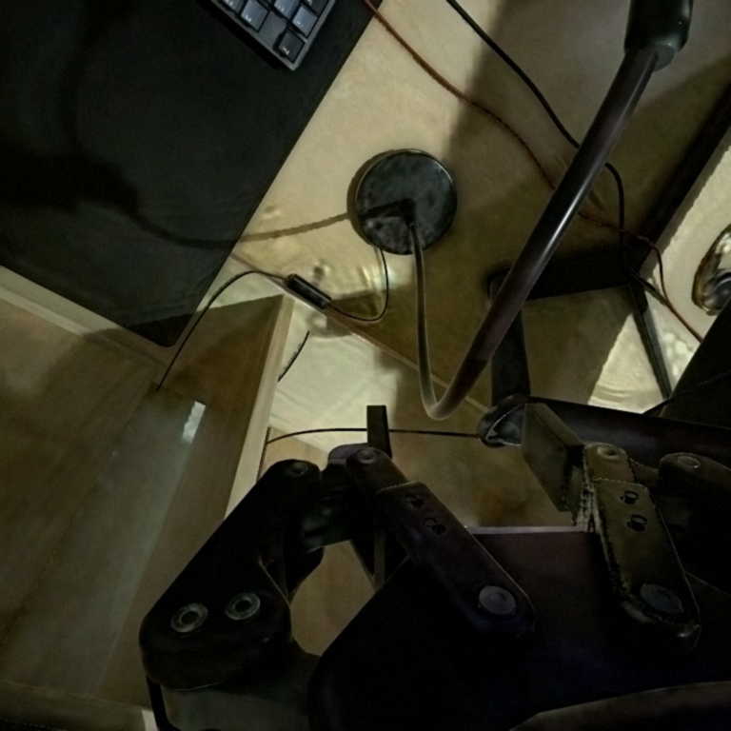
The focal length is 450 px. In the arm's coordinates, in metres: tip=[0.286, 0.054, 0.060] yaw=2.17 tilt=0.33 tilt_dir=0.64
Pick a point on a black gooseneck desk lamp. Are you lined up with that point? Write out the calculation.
Black gooseneck desk lamp: at (395, 201)
Going straight down, the gripper lands at: (449, 414)
Gap right in the picture ≈ 0.008 m (as if seen from straight overhead; perspective puts the point's pixel left of the landing spot)
Gap up in the picture ≈ -0.037 m (as if seen from straight overhead; perspective puts the point's pixel above the landing spot)
Picture right, in the arm's axes = (cos(yaw), sin(yaw)) = (cos(2.17), sin(2.17)) = (-0.564, 0.826)
Picture up, in the arm's axes = (-sin(yaw), cos(yaw)) = (-0.826, -0.564)
Move = gap right × picture right + gap up × picture up = 0.008 × (-0.564, 0.826) + (-0.037) × (-0.826, -0.564) = (0.026, 0.027) m
Target = tip + move = (0.286, 0.054) + (0.026, 0.027) = (0.312, 0.081) m
Length of the move = √(0.026² + 0.027²) = 0.037 m
Lined up (within 0.02 m)? 0.037 ≥ 0.02, so no
